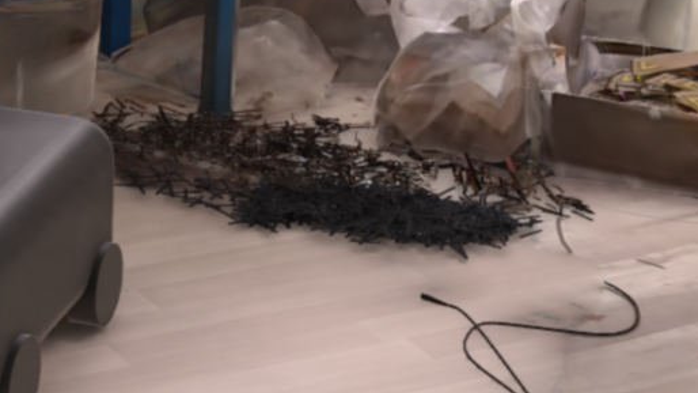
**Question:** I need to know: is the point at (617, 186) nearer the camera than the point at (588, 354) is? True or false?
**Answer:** False

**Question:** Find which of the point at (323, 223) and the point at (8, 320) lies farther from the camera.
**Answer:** The point at (323, 223)

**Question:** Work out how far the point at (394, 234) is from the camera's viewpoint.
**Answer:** Approximately 3.57 m

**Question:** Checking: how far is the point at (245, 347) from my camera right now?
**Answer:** Approximately 3.25 m

